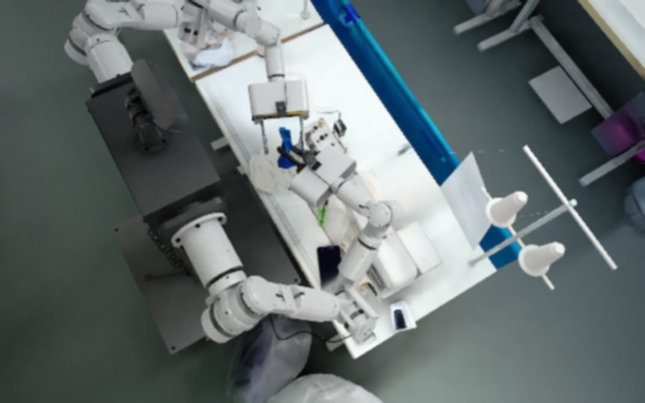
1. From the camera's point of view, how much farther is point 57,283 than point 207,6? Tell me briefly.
Estimated 0.80 meters.
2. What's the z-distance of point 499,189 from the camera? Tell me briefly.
Depth: 2.64 meters.
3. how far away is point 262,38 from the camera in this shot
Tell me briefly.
1.39 meters, roughly.
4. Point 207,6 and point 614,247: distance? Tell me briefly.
Around 2.25 meters.
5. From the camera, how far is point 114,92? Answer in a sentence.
It's roughly 1.15 meters from the lens.
